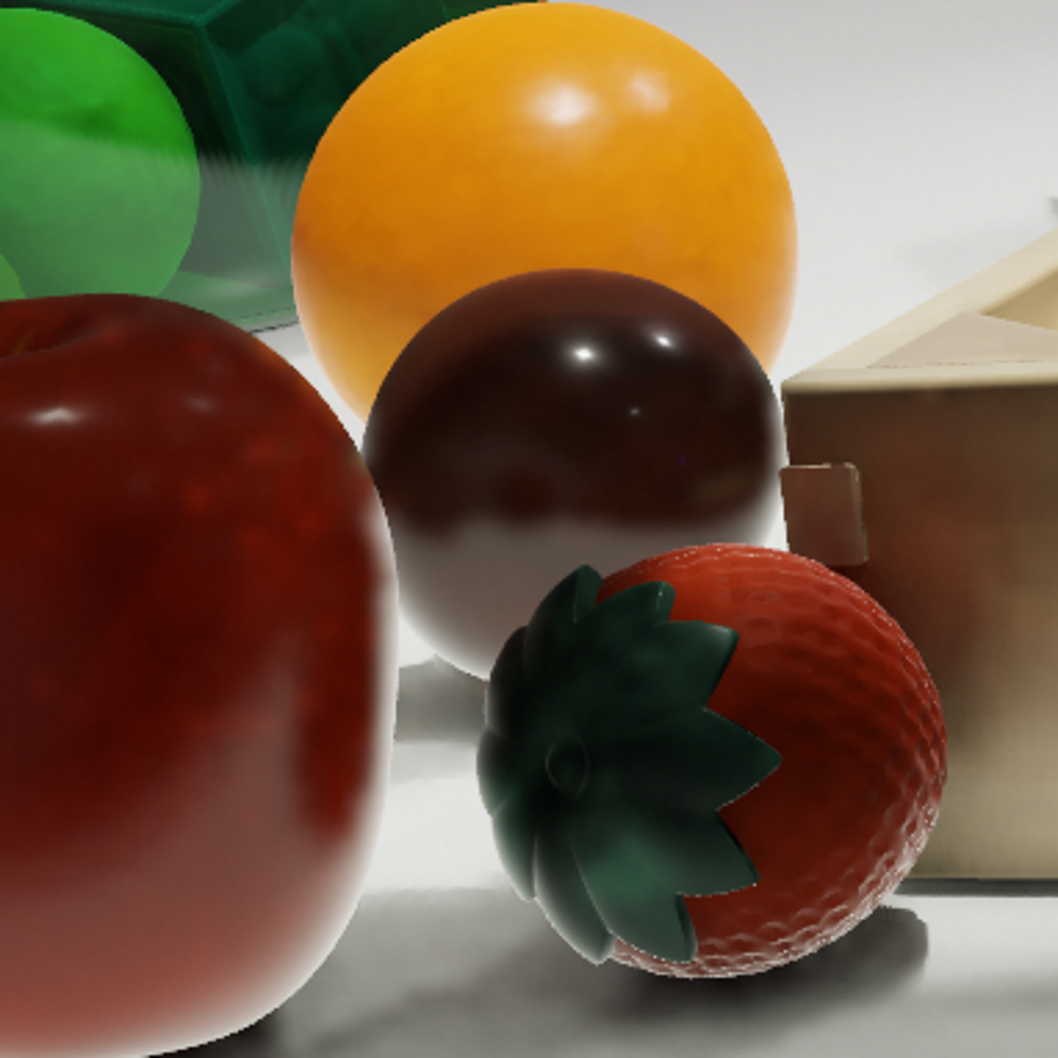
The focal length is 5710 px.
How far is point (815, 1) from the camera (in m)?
1.383
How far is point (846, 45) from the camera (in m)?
1.291
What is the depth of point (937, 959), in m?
0.568
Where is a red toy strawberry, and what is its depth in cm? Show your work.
Pixel: (660, 804)
Opposite edges: (482, 801), (944, 721)
Size in the image = √((944 - 482)² + (801 - 721)²) = 469 px
Physical size ≈ 4.6 cm
Distance from the camera = focal length · physical size / size in the image = 5710 · 4.6 / 469 = 56.0 cm
